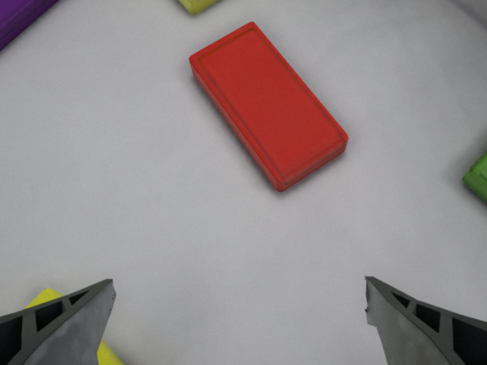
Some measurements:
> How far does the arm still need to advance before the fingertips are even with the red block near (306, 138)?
7 cm
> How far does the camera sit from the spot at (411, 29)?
22 cm
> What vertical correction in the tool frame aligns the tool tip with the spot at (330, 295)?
2 cm down
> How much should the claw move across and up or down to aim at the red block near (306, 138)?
2 cm right, 3 cm up
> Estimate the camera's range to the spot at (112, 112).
21 cm
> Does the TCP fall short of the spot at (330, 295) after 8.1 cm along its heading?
No
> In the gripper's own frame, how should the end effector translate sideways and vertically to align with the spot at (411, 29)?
7 cm right, 6 cm up
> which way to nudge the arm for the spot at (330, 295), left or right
Right
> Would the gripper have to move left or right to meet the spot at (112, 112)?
Left
